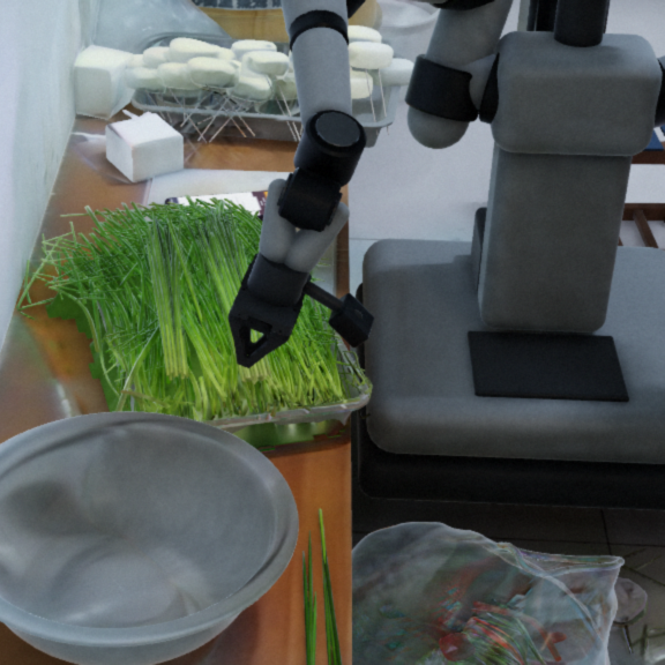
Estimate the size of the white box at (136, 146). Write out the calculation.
Actual size ≈ 12.0 cm
Opposite edges: (106, 146), (183, 146)
Size in pixels = 183 − 106 = 77 px
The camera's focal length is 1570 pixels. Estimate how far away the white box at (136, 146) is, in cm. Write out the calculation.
Depth = focal length × actual size / size in pixels = 1570 × 12.0 / 77 = 244.7 cm
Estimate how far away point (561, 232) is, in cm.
205.6
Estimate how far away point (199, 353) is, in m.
1.79
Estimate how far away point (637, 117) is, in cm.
192.9
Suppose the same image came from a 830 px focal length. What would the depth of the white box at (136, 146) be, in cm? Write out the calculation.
Depth = focal length × actual size / size in pixels = 830 × 12.0 / 77 = 129.4 cm
